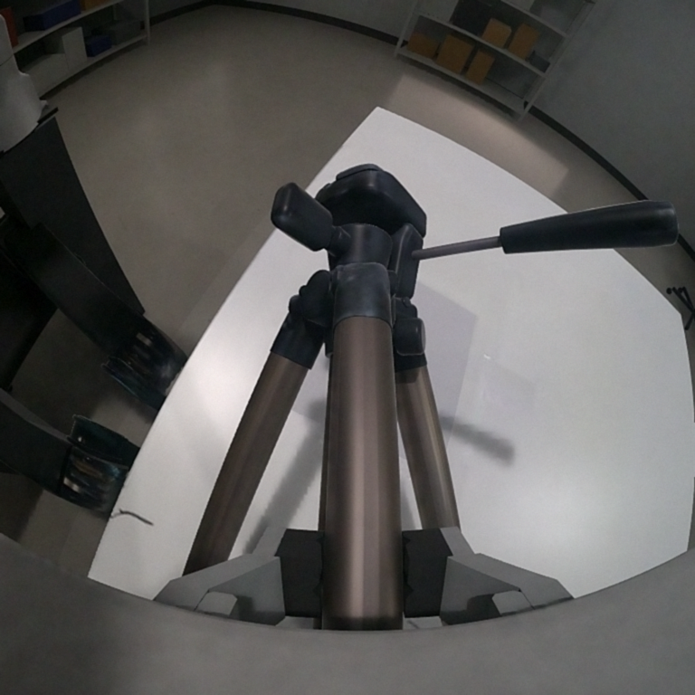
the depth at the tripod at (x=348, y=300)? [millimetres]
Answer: 114 mm
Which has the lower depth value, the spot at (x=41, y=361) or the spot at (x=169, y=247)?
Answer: the spot at (x=41, y=361)
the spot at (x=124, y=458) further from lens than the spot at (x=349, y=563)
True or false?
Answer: true
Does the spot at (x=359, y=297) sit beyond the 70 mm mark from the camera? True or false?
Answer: true
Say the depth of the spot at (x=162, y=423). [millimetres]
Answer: 242 mm
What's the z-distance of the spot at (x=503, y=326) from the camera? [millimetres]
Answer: 356 mm
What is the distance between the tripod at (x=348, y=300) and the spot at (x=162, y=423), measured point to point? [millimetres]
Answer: 208 mm
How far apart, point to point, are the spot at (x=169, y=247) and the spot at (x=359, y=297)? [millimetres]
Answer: 1244 mm
